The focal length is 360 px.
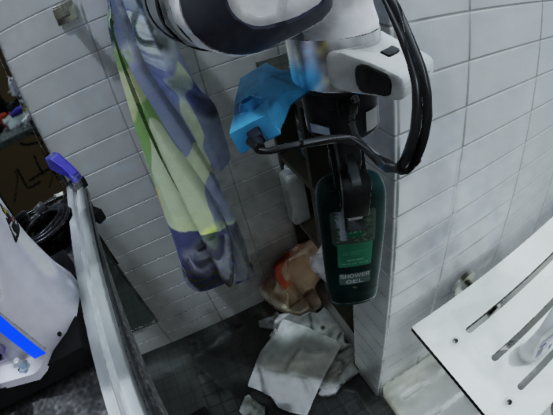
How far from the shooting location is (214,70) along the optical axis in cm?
88.9

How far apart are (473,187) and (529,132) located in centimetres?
19.7

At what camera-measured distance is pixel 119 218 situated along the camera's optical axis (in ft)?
3.277

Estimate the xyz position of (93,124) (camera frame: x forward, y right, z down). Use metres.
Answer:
(0.824, -0.465, -0.208)

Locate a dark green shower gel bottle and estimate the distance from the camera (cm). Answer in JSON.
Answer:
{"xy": [352, 279], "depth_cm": 48.5}

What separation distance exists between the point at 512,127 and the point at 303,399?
38.96 inches

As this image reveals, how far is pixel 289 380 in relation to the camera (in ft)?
3.697

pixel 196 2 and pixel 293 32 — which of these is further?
pixel 293 32

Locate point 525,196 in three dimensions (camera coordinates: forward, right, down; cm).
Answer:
(76.2, 62.5, -2.2)

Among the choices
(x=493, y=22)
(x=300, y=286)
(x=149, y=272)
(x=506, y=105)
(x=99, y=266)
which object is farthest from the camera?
(x=300, y=286)

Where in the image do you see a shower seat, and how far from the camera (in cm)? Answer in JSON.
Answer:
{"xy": [496, 405], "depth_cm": 54.7}

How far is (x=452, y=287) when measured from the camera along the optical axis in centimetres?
81.7

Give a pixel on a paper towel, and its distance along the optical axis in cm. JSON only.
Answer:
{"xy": [286, 360], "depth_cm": 117.8}

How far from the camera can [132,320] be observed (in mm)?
1224

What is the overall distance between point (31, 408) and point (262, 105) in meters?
0.386

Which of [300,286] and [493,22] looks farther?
[300,286]

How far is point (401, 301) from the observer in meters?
0.721

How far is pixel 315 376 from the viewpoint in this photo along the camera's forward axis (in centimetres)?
112.5

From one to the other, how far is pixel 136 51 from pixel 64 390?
62.0 cm

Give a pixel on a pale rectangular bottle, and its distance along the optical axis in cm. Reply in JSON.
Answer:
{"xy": [290, 190], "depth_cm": 109.1}

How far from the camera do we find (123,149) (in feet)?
2.941
